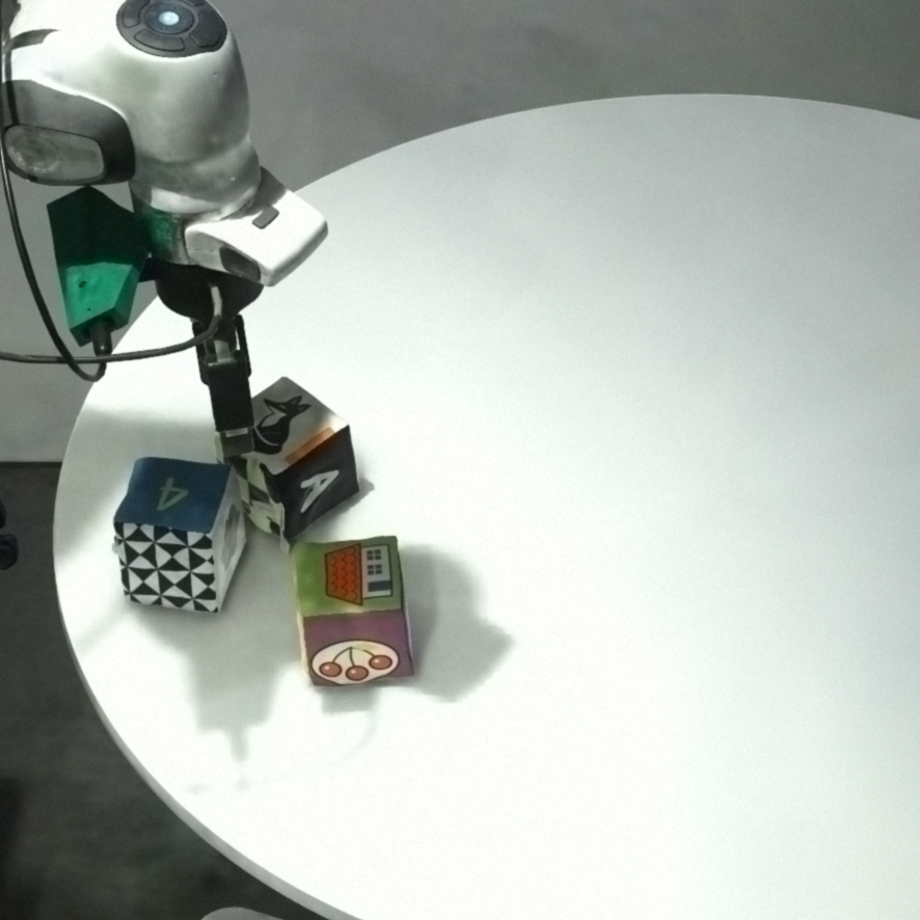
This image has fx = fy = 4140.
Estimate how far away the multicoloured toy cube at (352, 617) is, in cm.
301.9
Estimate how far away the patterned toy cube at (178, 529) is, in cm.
309.8
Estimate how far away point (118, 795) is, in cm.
396.9
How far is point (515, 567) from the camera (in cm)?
312.6
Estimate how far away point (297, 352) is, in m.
3.313
